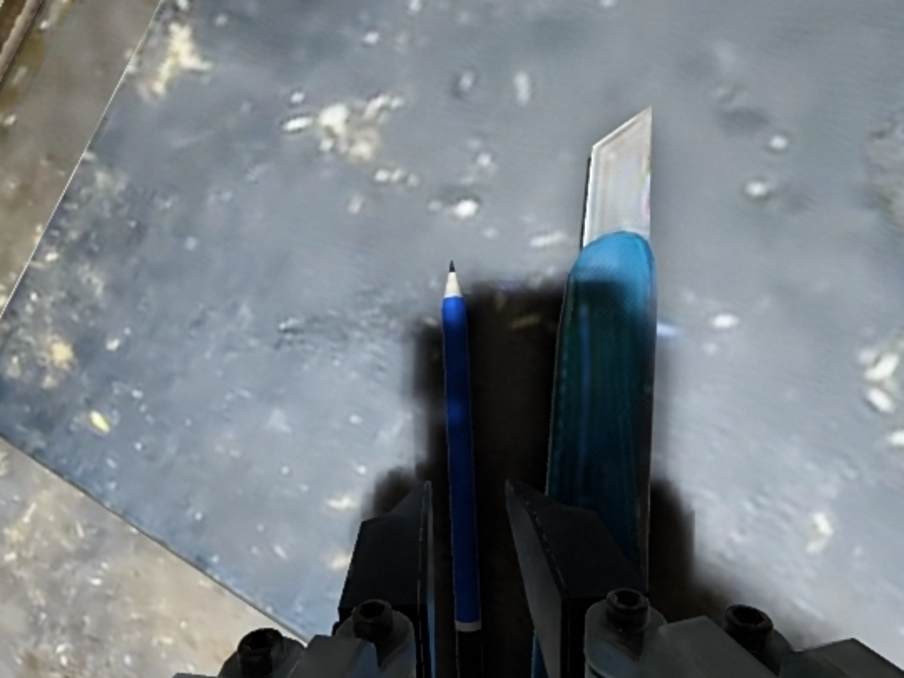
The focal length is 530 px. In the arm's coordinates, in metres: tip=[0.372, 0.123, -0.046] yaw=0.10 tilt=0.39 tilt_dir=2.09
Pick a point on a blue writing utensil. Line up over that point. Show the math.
Blue writing utensil: pixel (452, 369)
Where the gripper would land: (479, 482)
Error right in the picture ≈ -0.006 m
Error up in the picture ≈ 0.034 m
Picture right, in the arm's axes = (cos(yaw), sin(yaw)) = (cos(0.10), sin(0.10)) = (0.995, 0.100)
Picture up, in the arm's axes = (-sin(yaw), cos(yaw)) = (-0.100, 0.995)
Move = error right × picture right + error up × picture up = -0.006 × (0.995, 0.100) + 0.034 × (-0.100, 0.995) = (-0.009, 0.033) m
Target = tip + move = (0.372, 0.123) + (-0.009, 0.033) = (0.363, 0.156) m
Length of the move = √((-0.009)² + 0.033²) = 0.034 m
Lined up to begin with (within 0.02 m)? 0.034 ≥ 0.02, so no
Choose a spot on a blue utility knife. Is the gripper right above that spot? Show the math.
Blue utility knife: pixel (592, 309)
Where the gripper would land: (479, 482)
Error right in the picture ≈ 0.035 m
Error up in the picture ≈ 0.047 m
Picture right, in the arm's axes = (cos(yaw), sin(yaw)) = (cos(0.10), sin(0.10)) = (0.995, 0.100)
Picture up, in the arm's axes = (-sin(yaw), cos(yaw)) = (-0.100, 0.995)
Move = error right × picture right + error up × picture up = 0.035 × (0.995, 0.100) + 0.047 × (-0.100, 0.995) = (0.030, 0.050) m
Target = tip + move = (0.372, 0.123) + (0.030, 0.050) = (0.402, 0.173) m
Length of the move = √(0.030² + 0.050²) = 0.058 m
Lined up (within 0.02 m)? 0.058 ≥ 0.02, so no
